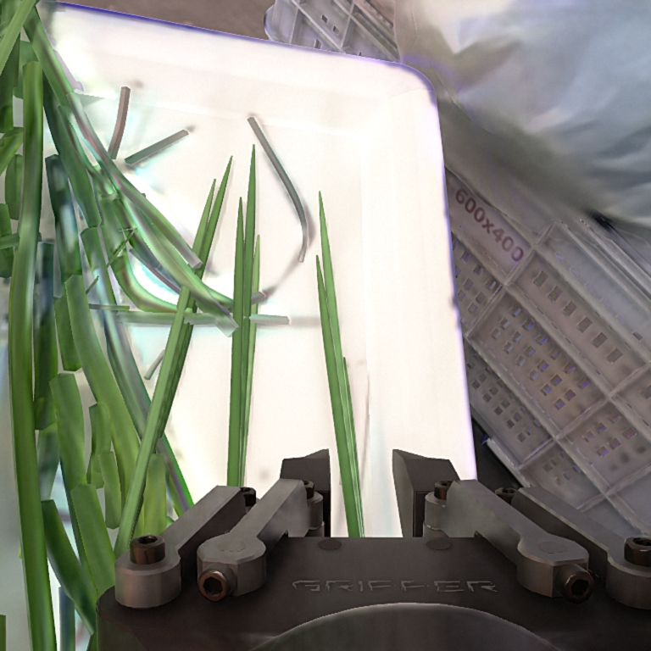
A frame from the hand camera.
Give the distance from the end effector fingertips to the long green leaf near [329, 304]. Report lengths in cm. Number only.
9.7
Determine the left-right offset of pixel [516, 169] from the fingertips. Report lengths in cm. Number only. Count left as positive.
-12.0
What's the horizontal offset of pixel [601, 102] from the tool tip in this view? Report lengths in cm. Number only. Count left as positive.
-13.8
Relative to my fingertips, how far to the side is pixel [135, 224]? Report lengths in cm. Number only. Use signs: + is left.
9.1
